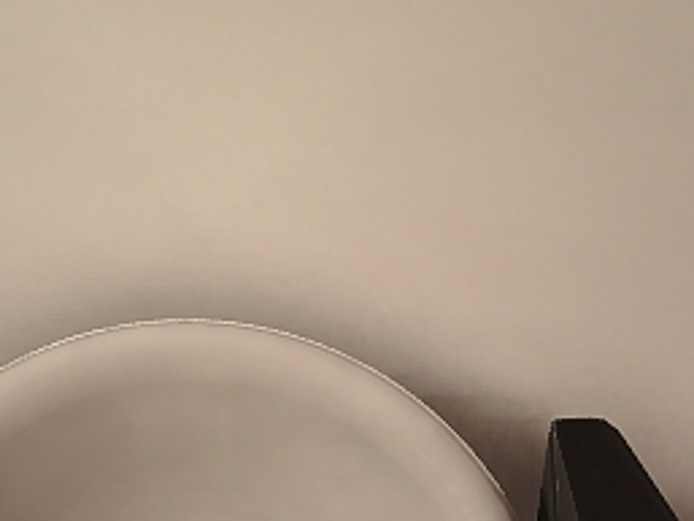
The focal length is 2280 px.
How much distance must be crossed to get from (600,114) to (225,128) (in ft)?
0.08

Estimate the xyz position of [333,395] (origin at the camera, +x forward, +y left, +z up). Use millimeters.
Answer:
(120, 1, -7)

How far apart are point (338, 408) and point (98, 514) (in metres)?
0.02

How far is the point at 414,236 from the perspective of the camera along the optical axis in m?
0.14

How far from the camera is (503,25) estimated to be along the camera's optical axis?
14.7cm

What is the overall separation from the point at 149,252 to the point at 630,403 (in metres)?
0.03

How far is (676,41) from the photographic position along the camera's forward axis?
149 millimetres

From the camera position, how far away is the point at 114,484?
0.12 m

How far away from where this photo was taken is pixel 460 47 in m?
0.15

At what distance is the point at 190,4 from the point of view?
0.481ft

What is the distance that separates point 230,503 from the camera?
127 millimetres

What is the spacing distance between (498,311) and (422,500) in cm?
2.1

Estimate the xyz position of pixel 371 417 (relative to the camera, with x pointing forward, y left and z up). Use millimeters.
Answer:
(120, -1, -8)

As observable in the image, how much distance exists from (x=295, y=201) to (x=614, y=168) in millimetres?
20

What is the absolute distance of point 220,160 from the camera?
0.14 metres

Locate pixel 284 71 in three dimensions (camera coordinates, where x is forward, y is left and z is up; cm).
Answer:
(14.5, 0.4, 1.2)

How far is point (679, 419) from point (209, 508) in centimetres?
3.0

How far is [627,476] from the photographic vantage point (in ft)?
0.37
